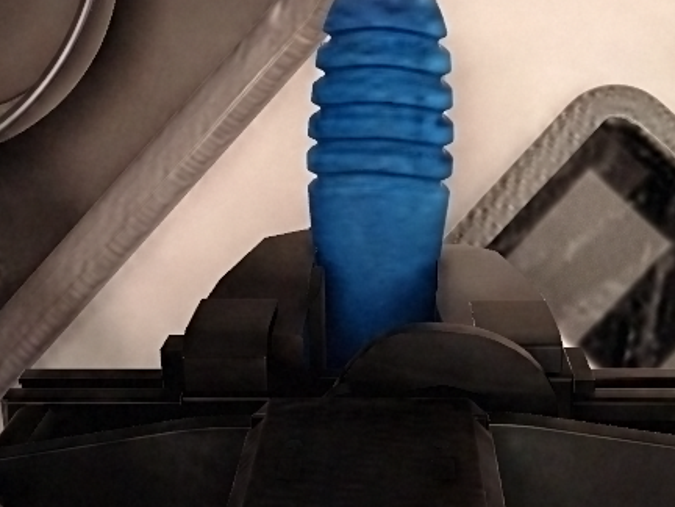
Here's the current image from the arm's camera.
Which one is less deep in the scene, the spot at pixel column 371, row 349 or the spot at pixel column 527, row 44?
spot at pixel column 371, row 349
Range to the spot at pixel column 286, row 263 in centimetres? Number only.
16.5
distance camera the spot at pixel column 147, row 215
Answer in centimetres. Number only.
23.8
